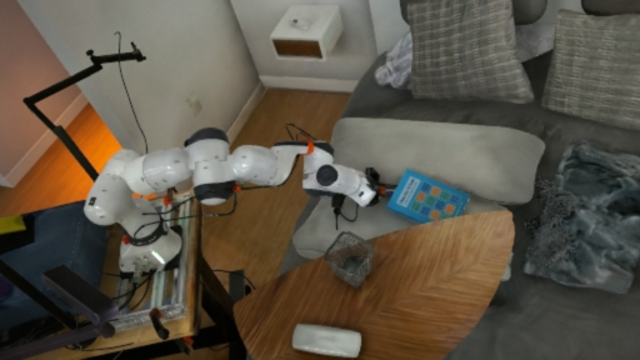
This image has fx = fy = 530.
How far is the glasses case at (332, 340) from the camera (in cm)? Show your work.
Actual size ≈ 16.6 cm
Edge pixels: (292, 335), (361, 345)
Size in pixels = √((361 − 292)² + (345 − 335)²) = 70 px
Depth = focal length × actual size ÷ size in pixels = 530 × 16.6 ÷ 70 = 125.7 cm
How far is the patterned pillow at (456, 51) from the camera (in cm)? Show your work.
Actual size ≈ 44.9 cm
Edge pixels: (412, 51), (517, 51)
Size in pixels = 517 − 412 = 105 px
Depth = focal length × actual size ÷ size in pixels = 530 × 44.9 ÷ 105 = 226.6 cm
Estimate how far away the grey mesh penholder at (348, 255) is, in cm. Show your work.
Actual size ≈ 12.3 cm
Edge pixels: (332, 243), (370, 272)
Size in pixels = √((370 − 332)² + (272 − 243)²) = 48 px
Depth = focal length × actual size ÷ size in pixels = 530 × 12.3 ÷ 48 = 135.8 cm
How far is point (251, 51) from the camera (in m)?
3.42
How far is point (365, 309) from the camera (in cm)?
130.0
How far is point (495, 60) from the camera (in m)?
2.11
